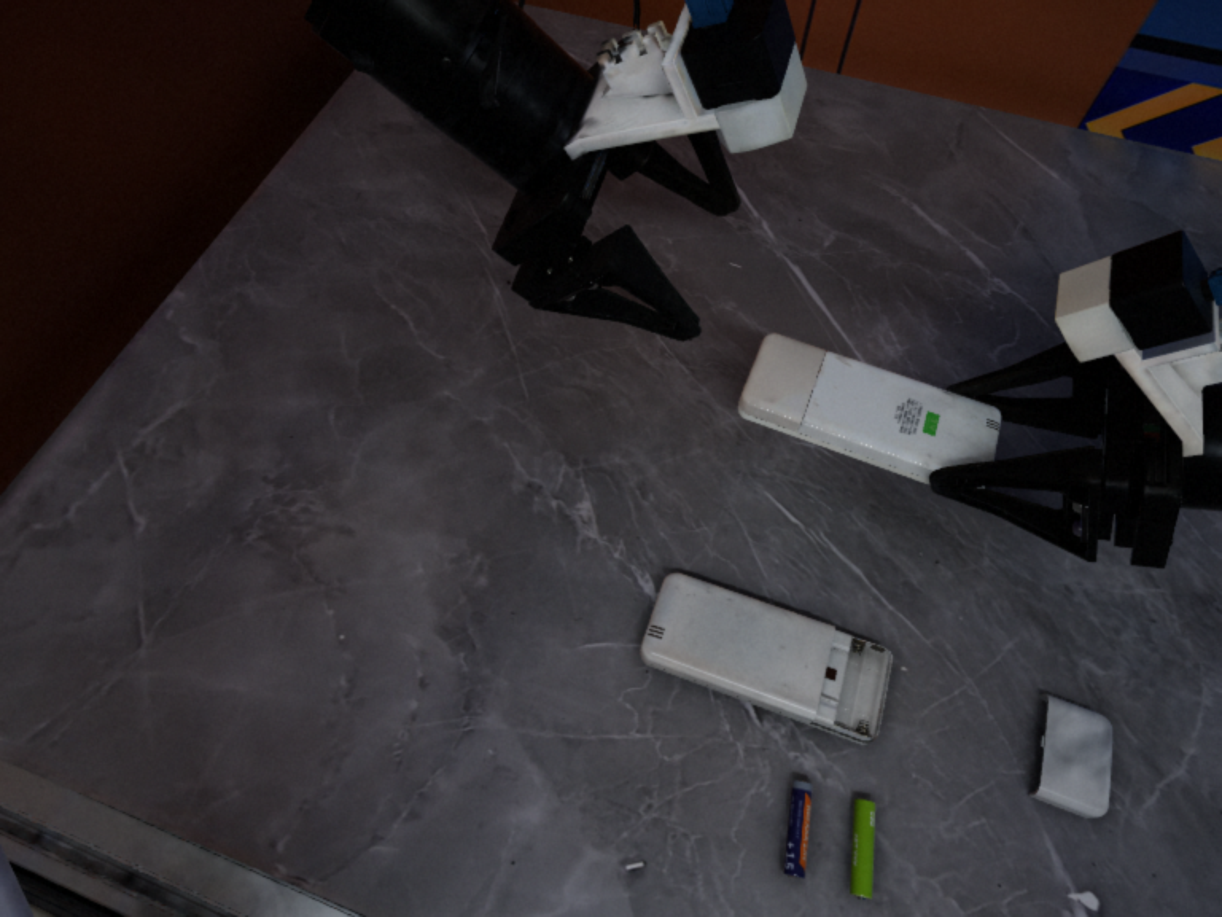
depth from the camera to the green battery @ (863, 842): 0.351 meters
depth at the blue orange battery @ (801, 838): 0.352 meters
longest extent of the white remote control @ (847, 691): 0.130 meters
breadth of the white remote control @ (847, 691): 0.054 meters
